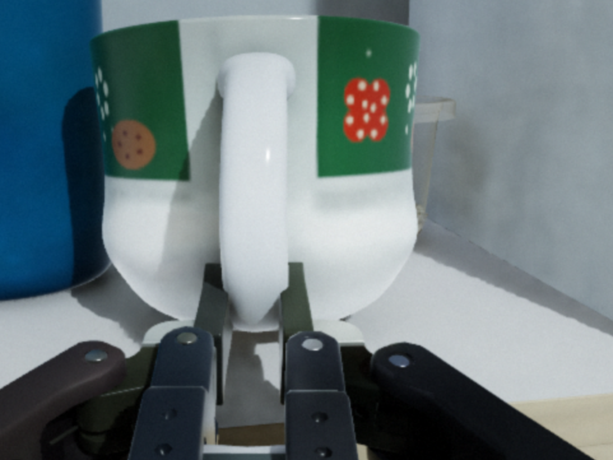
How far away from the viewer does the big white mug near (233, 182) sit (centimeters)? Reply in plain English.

Close to 16.5 centimeters.

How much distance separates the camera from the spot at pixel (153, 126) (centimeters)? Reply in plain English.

Roughly 20.6 centimeters from the viewpoint.

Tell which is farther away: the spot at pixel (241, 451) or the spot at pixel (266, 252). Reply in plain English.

I'd go with the spot at pixel (266, 252).

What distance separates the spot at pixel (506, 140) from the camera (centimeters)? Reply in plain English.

33.7 centimeters from the camera.

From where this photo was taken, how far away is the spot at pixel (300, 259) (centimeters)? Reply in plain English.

Estimated at 20.4 centimeters.

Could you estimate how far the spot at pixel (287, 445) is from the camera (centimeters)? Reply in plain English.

Depth: 11.7 centimeters.

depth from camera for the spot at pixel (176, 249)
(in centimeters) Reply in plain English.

It's 20.7 centimeters away.

